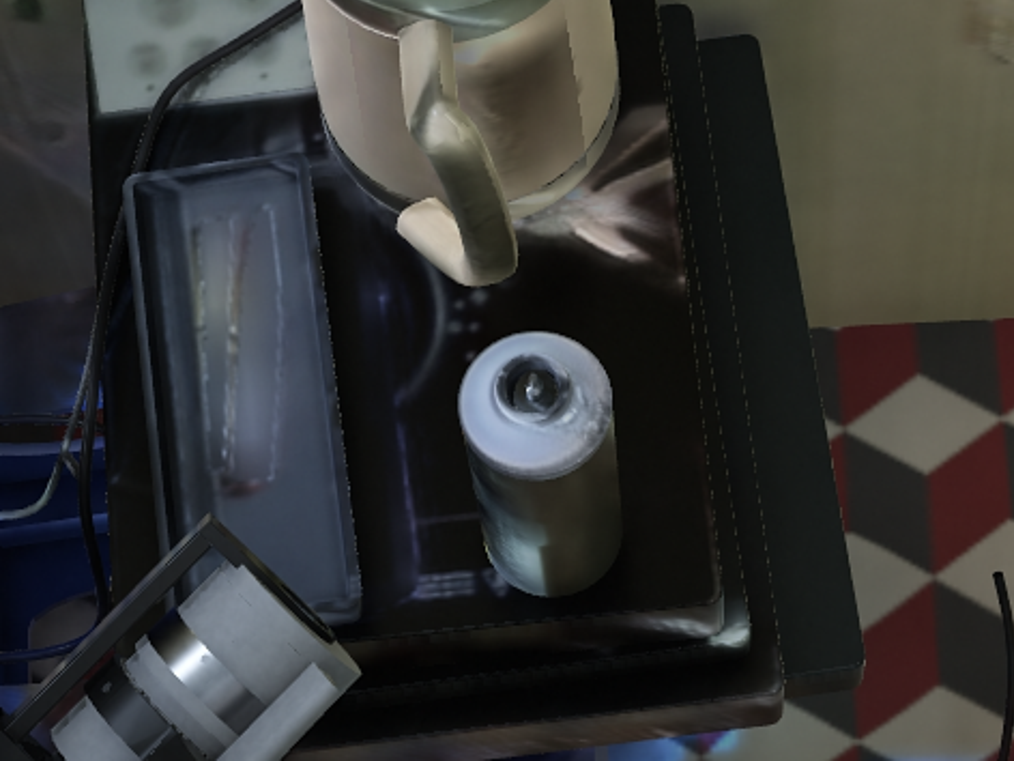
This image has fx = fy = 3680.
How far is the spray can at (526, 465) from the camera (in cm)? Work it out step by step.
True size ≈ 6.9 cm
Opposite edges: (470, 470), (616, 458)
Apparent size = sqrt((616 - 470)^2 + (470 - 458)^2) = 146 px
Distance = focal length * true size / apparent size = 3680 * 6.9 / 146 = 173.9 cm
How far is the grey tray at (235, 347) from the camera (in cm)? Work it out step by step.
True size ≈ 9.6 cm
Opposite edges: (146, 408), (336, 385)
Apparent size = sqrt((336 - 146)^2 + (408 - 385)^2) = 191 px
Distance = focal length * true size / apparent size = 3680 * 9.6 / 191 = 185.0 cm
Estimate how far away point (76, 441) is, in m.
2.40
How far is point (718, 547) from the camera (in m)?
1.90
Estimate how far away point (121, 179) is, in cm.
192.4
